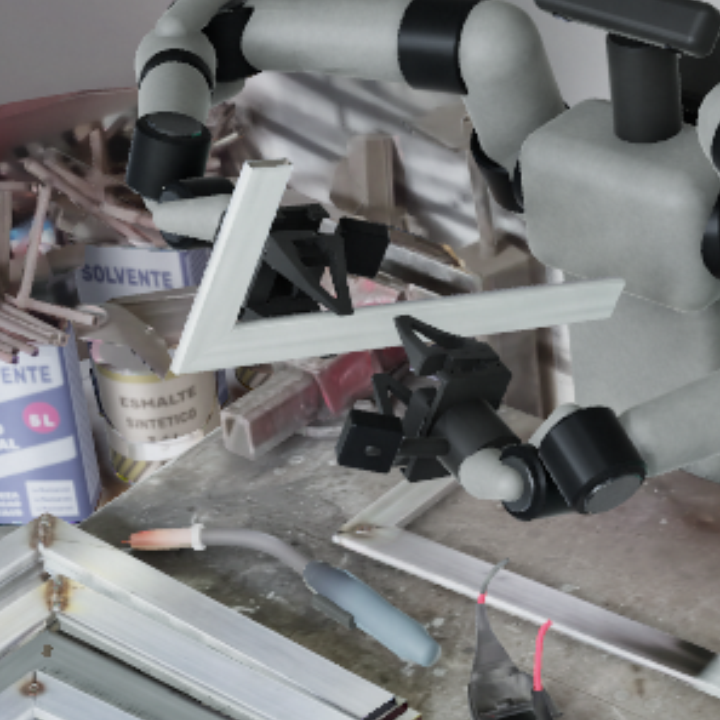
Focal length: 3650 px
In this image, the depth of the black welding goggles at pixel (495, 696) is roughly 294cm.
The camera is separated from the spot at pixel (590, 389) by 326cm.
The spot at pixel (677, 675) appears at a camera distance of 295cm.
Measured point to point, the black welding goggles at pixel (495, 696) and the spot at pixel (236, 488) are 42cm apart.
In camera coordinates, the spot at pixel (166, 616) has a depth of 306cm.
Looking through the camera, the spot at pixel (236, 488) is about 327cm away.
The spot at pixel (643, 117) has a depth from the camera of 308cm.
